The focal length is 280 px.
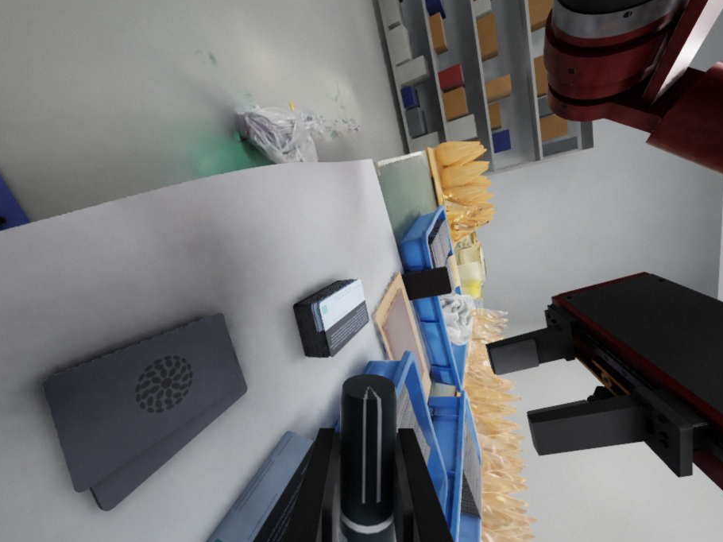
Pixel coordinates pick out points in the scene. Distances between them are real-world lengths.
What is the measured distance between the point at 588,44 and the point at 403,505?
303mm

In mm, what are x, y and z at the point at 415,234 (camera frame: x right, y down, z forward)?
(110, -79, 559)

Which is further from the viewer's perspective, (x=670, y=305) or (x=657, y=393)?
(x=670, y=305)

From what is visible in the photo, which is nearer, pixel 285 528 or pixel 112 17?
pixel 285 528

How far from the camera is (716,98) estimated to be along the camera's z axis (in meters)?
0.19

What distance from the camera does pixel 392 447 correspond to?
4.23 inches

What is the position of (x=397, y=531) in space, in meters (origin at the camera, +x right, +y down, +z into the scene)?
(0.012, 0.086, 0.098)

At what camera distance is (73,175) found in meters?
0.71

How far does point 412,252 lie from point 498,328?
0.78 metres

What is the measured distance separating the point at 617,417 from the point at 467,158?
95.6cm

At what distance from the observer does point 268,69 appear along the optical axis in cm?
135.8

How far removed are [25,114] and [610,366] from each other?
3.772 ft

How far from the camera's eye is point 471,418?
23.71 inches

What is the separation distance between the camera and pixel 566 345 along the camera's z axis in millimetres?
236

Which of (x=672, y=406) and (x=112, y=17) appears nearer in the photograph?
(x=672, y=406)

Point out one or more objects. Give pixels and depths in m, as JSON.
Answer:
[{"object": "blue bin", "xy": [455, 356], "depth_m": 0.711}, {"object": "pointed orange-tan ornaments", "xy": [461, 176], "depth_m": 0.921}]

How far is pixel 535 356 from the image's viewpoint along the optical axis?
0.783 feet

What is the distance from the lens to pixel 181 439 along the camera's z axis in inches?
6.61
